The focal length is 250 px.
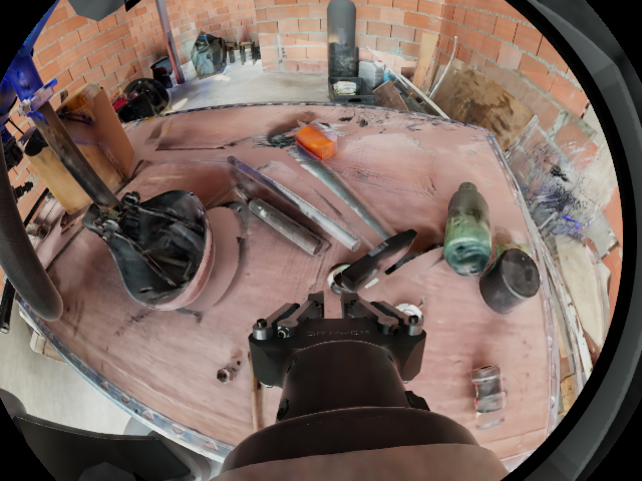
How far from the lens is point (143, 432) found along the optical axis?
53.6cm

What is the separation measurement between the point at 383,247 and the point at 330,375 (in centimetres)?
20.2

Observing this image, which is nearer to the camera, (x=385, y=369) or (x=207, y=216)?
(x=385, y=369)

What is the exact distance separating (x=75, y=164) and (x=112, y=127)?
318 mm

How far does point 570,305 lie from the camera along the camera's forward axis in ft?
2.100

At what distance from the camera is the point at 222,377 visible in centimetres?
20.2

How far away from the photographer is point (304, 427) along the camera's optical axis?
37 millimetres

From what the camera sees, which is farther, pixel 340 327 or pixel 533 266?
pixel 533 266

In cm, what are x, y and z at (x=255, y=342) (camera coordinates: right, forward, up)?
(-3.2, 11.0, -5.0)

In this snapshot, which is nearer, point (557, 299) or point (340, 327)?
point (340, 327)

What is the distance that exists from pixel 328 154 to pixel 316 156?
20mm

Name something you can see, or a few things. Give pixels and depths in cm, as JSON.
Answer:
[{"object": "dark grey round can", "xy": [492, 289], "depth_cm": 22.7}, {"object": "green container", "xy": [473, 208], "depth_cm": 25.5}]

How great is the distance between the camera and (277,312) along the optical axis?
0.135 m

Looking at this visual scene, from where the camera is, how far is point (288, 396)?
6.8 centimetres

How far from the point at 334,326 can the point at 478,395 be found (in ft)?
0.606

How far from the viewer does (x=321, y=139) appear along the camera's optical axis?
0.370 meters

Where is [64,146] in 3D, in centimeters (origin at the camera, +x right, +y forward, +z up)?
(-23.4, 12.4, 8.6)

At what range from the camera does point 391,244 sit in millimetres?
260
